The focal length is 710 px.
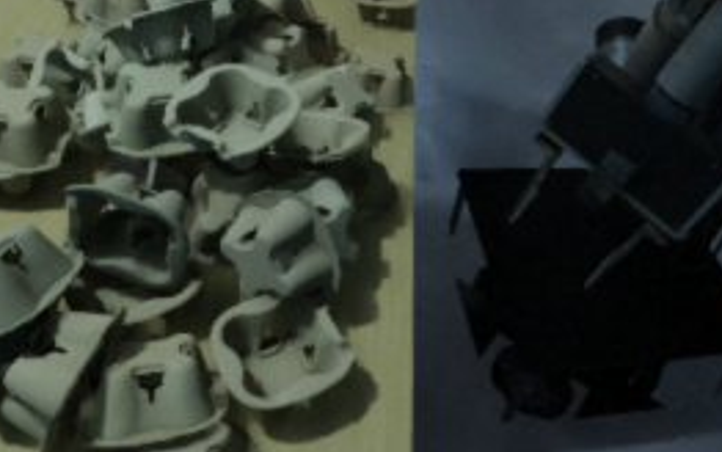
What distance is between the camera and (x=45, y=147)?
728 mm

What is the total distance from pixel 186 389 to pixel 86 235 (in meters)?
0.190

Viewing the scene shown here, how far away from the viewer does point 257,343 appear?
2.150 ft

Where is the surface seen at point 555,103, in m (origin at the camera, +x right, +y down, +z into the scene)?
(0.171, -0.108, 0.603)

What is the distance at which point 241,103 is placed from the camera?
71.6cm

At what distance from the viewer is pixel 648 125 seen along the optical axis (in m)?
0.559

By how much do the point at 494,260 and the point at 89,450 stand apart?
2.880ft

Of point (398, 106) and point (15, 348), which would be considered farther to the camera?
point (398, 106)

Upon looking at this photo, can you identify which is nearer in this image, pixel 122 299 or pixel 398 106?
pixel 122 299

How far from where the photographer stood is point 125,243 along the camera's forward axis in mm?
670

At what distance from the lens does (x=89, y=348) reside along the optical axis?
0.555m

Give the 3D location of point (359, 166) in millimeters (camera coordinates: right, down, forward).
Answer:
(0, -66, 783)

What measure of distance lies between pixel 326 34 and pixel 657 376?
94.9 cm

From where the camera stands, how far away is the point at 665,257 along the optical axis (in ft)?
4.297

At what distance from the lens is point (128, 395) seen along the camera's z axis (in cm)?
55.0

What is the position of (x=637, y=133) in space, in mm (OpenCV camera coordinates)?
(232, -77, 568)

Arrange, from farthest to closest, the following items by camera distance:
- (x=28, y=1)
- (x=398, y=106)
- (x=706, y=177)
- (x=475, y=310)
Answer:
1. (x=475, y=310)
2. (x=28, y=1)
3. (x=398, y=106)
4. (x=706, y=177)

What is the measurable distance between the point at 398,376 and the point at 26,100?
44.5cm

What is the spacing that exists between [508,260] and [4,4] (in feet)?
2.972

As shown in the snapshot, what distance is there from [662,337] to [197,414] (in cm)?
95.9

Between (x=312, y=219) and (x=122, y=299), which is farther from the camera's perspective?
(x=122, y=299)

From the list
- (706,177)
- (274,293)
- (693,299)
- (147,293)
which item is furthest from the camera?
(693,299)

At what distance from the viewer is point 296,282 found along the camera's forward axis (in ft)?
2.060
